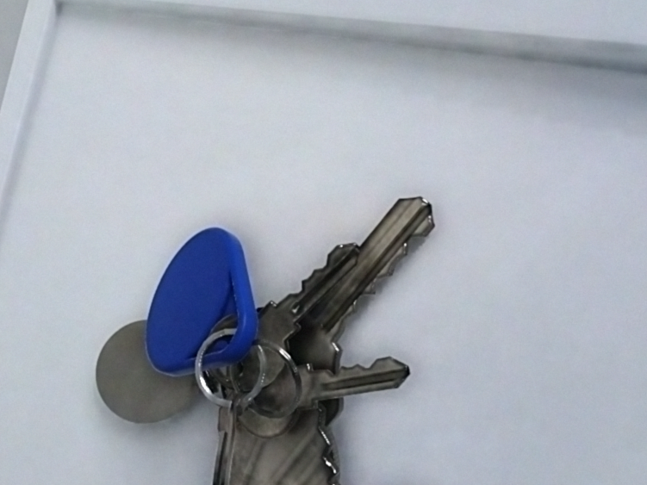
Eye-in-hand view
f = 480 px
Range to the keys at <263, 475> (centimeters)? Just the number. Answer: 8.3
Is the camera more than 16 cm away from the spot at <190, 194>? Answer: No.
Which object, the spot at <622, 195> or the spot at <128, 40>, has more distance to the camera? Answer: spot at <128, 40>
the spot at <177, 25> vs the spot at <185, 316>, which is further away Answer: spot at <177, 25>
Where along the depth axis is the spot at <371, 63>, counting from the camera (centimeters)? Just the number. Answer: 8.9
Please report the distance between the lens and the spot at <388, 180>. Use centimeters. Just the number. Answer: 8.5
